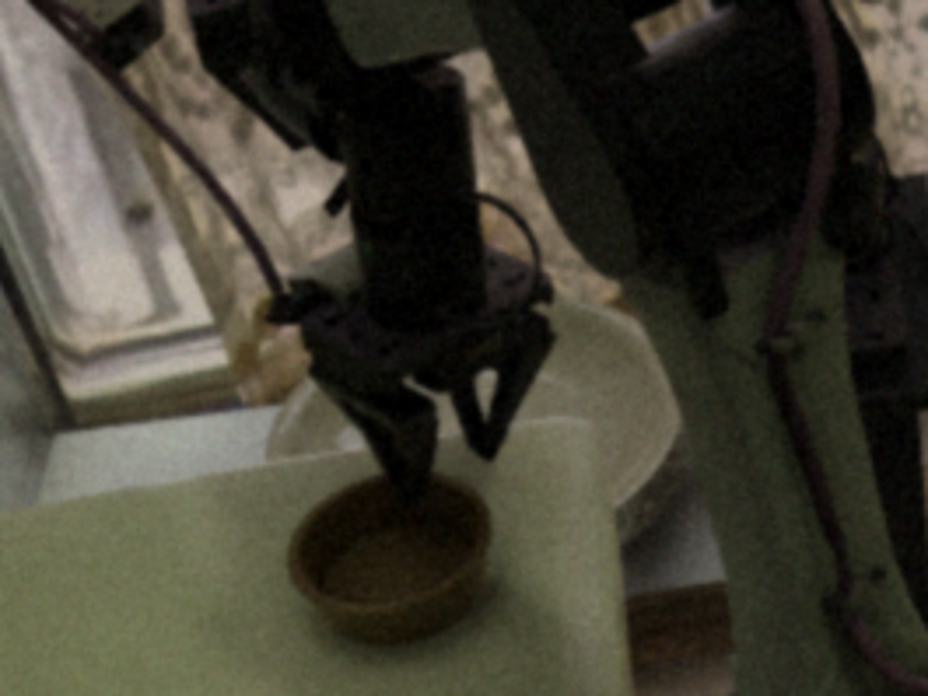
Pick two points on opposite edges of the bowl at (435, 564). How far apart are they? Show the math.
Real size ≈ 9.9 cm
Edges: (288, 559), (490, 559)
Size in pixels = 490 - 288 = 202 px
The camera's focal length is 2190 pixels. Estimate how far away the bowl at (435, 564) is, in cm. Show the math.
Distance from the camera = focal length * real size / size in pixels = 2190 * 9.9 / 202 = 107.3 cm
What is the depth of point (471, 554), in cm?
105.7
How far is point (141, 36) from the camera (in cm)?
111.4
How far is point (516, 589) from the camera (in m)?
1.039
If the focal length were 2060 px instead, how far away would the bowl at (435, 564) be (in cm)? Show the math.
Distance from the camera = focal length * real size / size in pixels = 2060 * 9.9 / 202 = 101.0 cm
